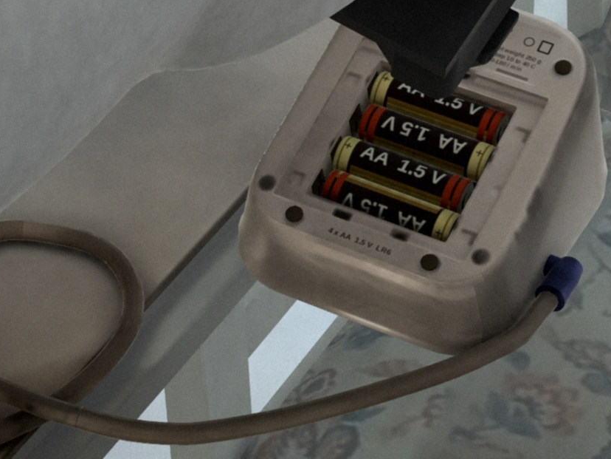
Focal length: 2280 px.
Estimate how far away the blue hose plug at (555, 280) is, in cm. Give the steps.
Real size ≈ 1.2 cm
Edge pixels: (544, 276), (575, 288)
Size in the image = √((575 − 544)² + (288 − 276)²) = 33 px
Distance = focal length × real size ÷ size in the image = 2280 × 1.2 ÷ 33 = 82.9 cm
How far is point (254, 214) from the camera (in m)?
0.791
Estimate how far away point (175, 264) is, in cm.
81.2
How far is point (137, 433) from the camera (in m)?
0.733
